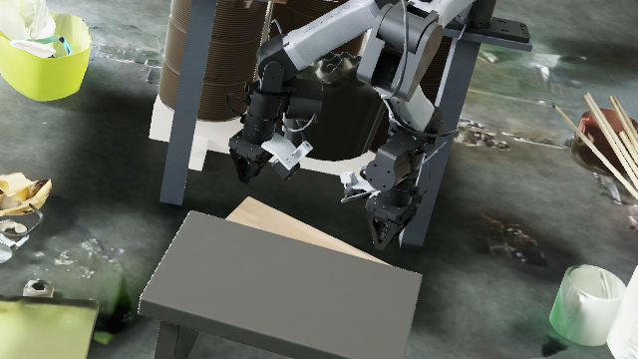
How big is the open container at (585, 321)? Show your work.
Actual span ≈ 14.7 cm
Edge pixels: (572, 341), (600, 268)
Span in the image = √((600 − 572)² + (341 − 268)²) = 78 px
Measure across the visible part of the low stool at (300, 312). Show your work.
Actual span ≈ 38.0 cm
Edge pixels: (150, 279), (408, 336)
Span in the image = √((408 − 150)² + (336 − 279)²) = 264 px
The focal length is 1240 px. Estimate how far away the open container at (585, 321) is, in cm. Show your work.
Distance = focal length × actual span / span in the image = 1240 × 14.7 / 78 = 233.7 cm
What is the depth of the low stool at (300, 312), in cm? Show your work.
Distance = focal length × actual span / span in the image = 1240 × 38.0 / 264 = 178.5 cm
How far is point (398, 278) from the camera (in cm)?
190.8
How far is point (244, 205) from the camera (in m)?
2.359
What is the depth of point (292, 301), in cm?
180.1
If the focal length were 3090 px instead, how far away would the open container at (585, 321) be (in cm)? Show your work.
Distance = focal length × actual span / span in the image = 3090 × 14.7 / 78 = 582.3 cm
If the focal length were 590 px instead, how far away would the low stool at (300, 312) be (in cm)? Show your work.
Distance = focal length × actual span / span in the image = 590 × 38.0 / 264 = 84.9 cm
